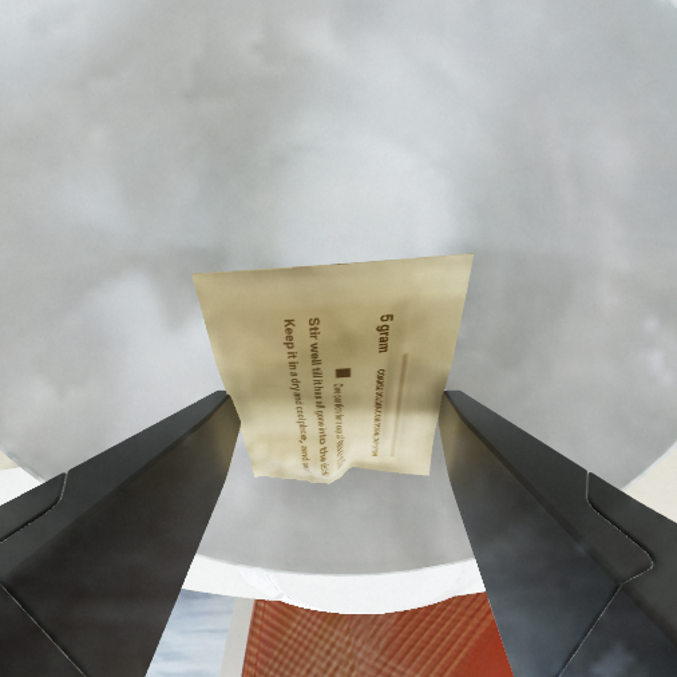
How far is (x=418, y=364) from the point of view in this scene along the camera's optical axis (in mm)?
79

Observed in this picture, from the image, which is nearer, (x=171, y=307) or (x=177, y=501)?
(x=177, y=501)

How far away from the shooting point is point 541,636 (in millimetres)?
49

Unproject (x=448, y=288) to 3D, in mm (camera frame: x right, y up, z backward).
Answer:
(20, 9, -68)

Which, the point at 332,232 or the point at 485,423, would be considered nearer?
the point at 485,423

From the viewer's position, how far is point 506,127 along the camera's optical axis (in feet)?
0.313

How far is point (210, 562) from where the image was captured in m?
0.290

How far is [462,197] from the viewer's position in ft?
0.389

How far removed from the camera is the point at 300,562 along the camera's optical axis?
13.9 cm

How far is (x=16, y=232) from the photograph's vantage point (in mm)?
89

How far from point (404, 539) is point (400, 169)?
0.422ft

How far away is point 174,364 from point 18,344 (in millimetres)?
50

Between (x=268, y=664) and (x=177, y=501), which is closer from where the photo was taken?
(x=177, y=501)

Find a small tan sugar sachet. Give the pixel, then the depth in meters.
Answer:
(274,339), 0.074 meters

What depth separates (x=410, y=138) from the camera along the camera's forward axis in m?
0.108

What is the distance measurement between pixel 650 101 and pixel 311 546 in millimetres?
156

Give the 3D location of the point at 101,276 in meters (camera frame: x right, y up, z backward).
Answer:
(-0.070, 0.019, -0.117)

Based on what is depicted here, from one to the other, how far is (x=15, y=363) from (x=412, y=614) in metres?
0.895
